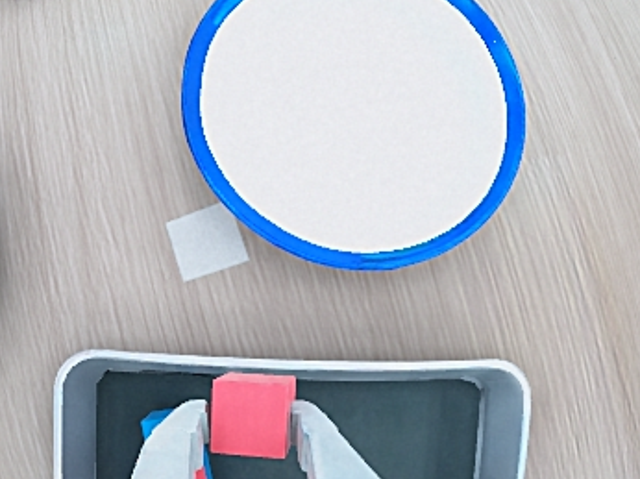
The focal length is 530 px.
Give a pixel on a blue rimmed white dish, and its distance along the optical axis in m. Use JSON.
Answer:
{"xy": [407, 98], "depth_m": 0.237}

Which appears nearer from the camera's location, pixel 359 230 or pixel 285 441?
pixel 285 441

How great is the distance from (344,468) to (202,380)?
115 mm

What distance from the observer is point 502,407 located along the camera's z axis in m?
0.217

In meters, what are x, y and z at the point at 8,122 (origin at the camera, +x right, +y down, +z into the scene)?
(-0.149, -0.056, 0.220)

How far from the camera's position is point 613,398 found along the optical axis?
0.236 m

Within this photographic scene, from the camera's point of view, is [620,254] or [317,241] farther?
[620,254]

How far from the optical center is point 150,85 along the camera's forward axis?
230mm

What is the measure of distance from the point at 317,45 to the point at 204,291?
0.123 metres

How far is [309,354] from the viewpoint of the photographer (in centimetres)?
22.3

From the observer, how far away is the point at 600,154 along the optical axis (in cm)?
25.1

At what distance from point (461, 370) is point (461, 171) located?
0.084 m

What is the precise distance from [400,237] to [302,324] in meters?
0.056

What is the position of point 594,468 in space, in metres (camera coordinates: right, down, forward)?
(0.143, 0.116, 0.231)

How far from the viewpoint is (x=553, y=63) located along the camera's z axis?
255mm

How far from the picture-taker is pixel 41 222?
217 millimetres

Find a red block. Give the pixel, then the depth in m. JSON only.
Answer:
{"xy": [258, 428], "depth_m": 0.132}

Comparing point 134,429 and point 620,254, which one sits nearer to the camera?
point 134,429

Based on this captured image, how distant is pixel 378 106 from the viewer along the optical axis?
0.237 meters
